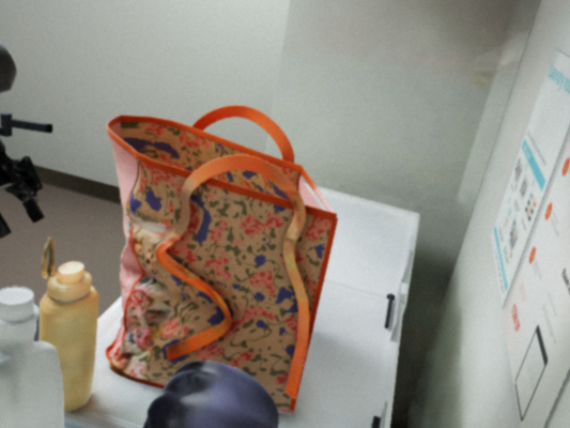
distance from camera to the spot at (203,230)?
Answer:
approximately 102 centimeters
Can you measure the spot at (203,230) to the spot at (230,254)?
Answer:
approximately 6 centimeters
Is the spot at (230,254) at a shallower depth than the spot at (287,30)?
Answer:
yes
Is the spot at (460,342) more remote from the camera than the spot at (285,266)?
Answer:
yes
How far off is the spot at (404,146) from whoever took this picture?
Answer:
approximately 216 centimeters
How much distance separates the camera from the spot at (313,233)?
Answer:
approximately 95 centimeters
